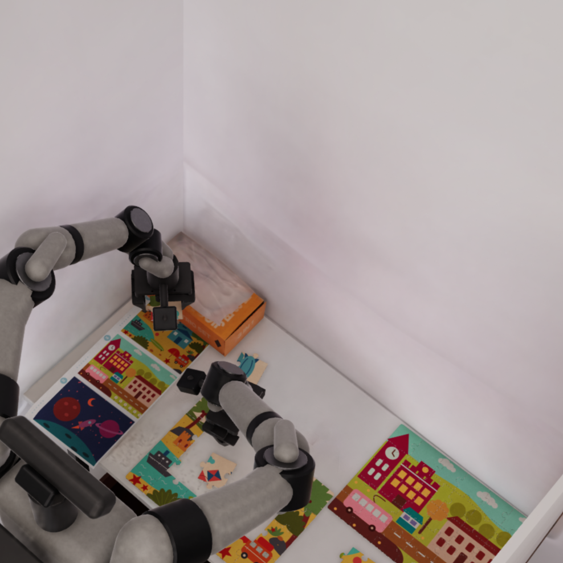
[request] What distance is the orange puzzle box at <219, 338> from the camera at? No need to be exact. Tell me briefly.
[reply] Around 2.2 m.
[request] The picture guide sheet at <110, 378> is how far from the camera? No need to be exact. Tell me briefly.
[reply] Close to 2.2 m.
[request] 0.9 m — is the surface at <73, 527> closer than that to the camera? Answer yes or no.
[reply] No.
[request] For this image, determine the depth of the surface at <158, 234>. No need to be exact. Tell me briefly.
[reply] I'd say 2.0 m.
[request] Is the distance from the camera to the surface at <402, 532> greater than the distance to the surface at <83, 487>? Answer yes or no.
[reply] Yes.
